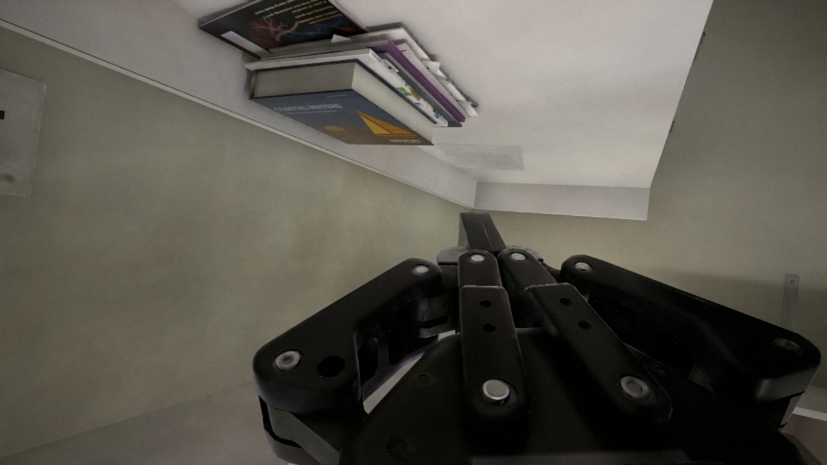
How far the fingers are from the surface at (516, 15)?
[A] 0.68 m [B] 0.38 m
B
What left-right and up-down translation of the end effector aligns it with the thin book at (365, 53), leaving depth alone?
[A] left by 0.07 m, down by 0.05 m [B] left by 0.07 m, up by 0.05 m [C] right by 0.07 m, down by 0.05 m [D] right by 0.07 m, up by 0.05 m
B
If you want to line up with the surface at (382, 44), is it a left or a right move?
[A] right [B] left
B
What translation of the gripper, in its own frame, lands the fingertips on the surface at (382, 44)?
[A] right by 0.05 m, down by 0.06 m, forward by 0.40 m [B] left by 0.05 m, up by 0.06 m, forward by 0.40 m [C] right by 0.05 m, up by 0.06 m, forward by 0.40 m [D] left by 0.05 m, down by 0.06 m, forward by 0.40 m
B
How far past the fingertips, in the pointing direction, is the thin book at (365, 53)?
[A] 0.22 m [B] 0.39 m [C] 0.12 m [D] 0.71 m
B
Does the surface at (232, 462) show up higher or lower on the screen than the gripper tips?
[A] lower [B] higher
A
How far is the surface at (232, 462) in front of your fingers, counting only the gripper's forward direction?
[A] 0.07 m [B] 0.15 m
B
